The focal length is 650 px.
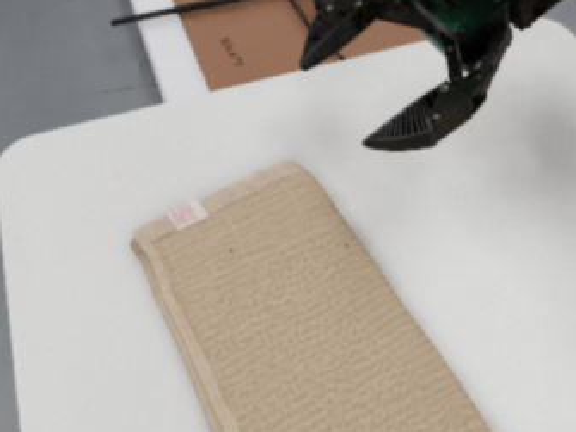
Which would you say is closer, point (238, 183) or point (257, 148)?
point (238, 183)

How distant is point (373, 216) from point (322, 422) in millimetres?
182

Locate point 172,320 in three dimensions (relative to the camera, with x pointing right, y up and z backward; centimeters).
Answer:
(-8.7, -7.8, -49.3)

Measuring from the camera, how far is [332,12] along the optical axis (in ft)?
1.791

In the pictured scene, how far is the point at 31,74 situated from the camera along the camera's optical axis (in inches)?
68.25

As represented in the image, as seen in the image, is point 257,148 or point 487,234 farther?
point 257,148

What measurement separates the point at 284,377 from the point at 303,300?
61mm

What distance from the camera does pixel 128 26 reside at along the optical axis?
1.849 meters

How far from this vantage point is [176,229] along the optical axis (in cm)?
52.7

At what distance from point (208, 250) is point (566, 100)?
0.378m

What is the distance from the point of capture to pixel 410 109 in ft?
1.588

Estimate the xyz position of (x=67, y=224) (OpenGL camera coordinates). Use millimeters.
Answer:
(-186, -7, -542)

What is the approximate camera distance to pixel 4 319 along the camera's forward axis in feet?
4.398

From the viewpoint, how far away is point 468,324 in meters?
0.505

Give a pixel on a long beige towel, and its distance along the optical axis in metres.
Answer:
[315, 384], 0.466 metres

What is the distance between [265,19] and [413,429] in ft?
4.713

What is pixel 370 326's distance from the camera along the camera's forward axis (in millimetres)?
489

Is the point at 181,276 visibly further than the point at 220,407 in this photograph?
Yes
